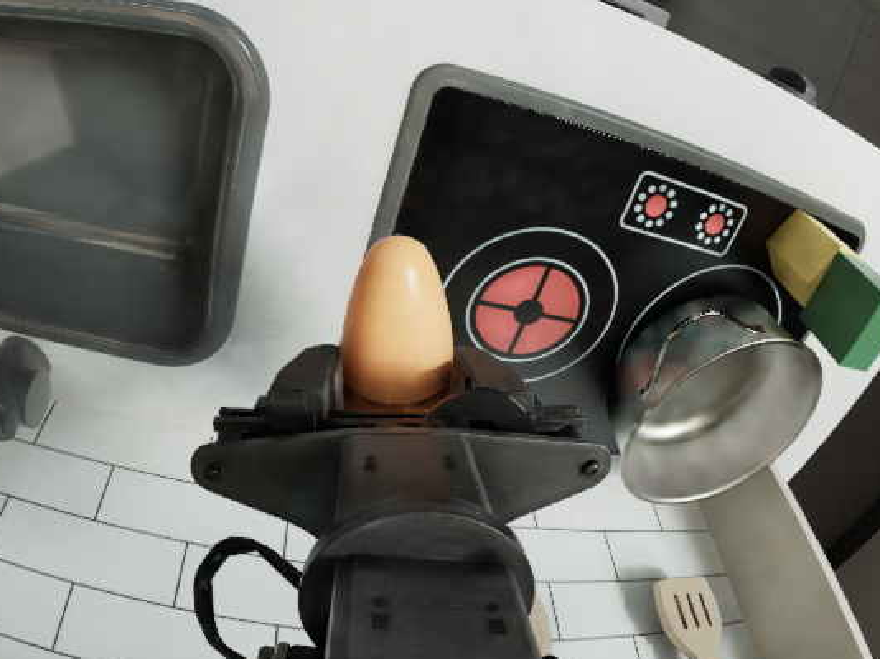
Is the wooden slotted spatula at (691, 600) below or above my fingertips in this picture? Below
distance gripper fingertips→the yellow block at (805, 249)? 207 millimeters
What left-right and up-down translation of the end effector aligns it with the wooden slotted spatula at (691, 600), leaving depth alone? Right by 174 millimeters, down by 160 millimeters
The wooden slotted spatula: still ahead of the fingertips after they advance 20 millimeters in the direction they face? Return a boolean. True
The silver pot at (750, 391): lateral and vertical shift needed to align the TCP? Right by 221 millimeters, down by 53 millimeters
